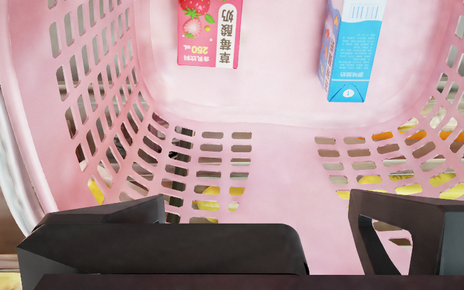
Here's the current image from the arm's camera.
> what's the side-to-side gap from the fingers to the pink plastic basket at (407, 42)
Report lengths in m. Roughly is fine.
0.18 m right
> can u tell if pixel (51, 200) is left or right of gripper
left
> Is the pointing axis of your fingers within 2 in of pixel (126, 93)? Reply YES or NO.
NO
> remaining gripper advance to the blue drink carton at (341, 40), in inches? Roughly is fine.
10 in
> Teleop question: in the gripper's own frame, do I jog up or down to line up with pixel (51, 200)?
down
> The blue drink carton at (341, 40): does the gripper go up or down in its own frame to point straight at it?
up
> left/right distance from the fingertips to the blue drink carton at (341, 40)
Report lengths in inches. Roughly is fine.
4 in right
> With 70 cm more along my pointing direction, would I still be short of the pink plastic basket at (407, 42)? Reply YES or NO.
NO
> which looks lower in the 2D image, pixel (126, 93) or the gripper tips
the gripper tips
